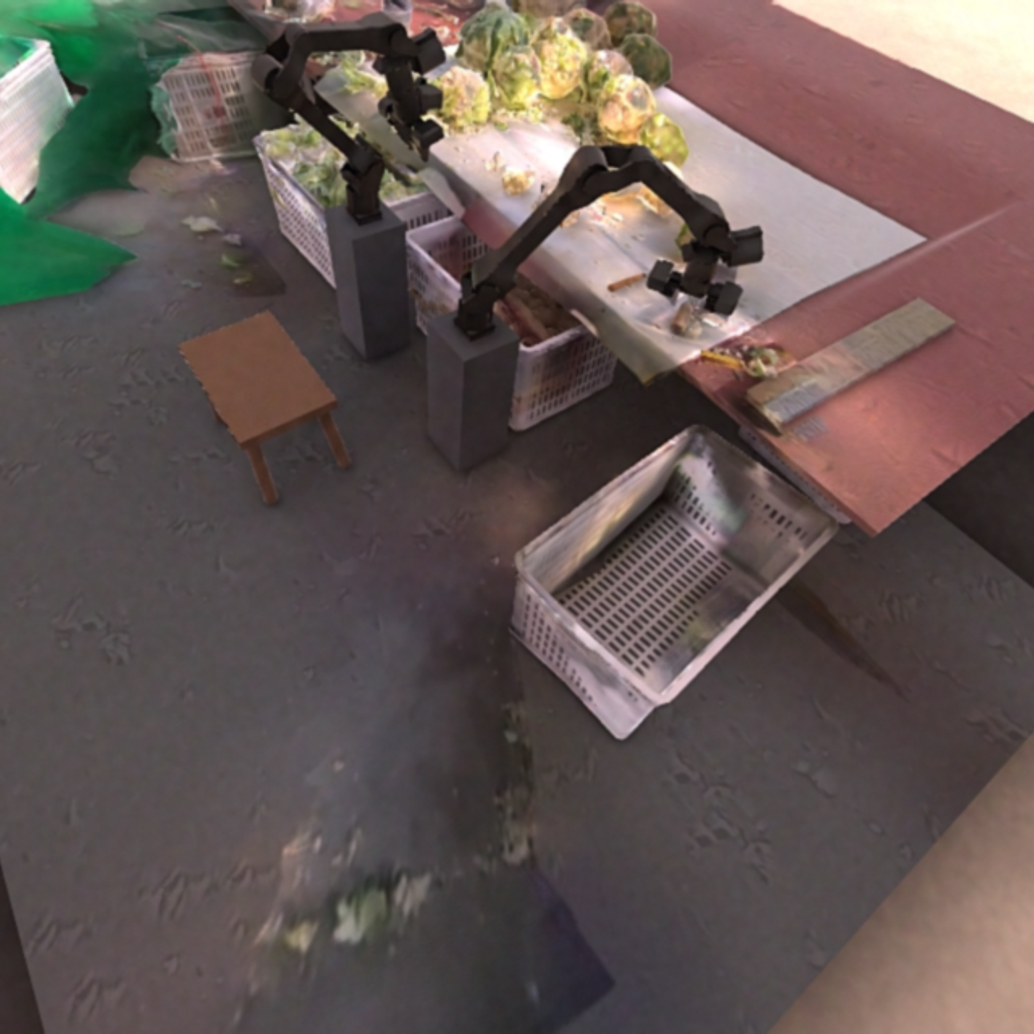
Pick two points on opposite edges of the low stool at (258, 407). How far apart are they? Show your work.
True span ≈ 22.0 cm
Opposite edges: (226, 424), (319, 377)
Span in pixels = √((319 − 226)² + (424 − 377)²) = 104 px
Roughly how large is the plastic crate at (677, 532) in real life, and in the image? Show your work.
True span ≈ 57.7 cm
Opposite edges: (550, 670), (757, 463)
Span in pixels = √((757 − 550)² + (670 − 463)²) = 293 px
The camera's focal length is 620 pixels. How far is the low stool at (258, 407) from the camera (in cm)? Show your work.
Distance from the camera = focal length × true span ÷ span in pixels = 620 × 22.0 ÷ 104 = 131.2 cm
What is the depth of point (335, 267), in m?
1.590
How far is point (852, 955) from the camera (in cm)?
104.4
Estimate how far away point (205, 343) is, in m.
1.403
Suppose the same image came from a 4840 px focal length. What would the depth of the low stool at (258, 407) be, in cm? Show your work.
Distance from the camera = focal length × true span ÷ span in pixels = 4840 × 22.0 ÷ 104 = 1023.8 cm
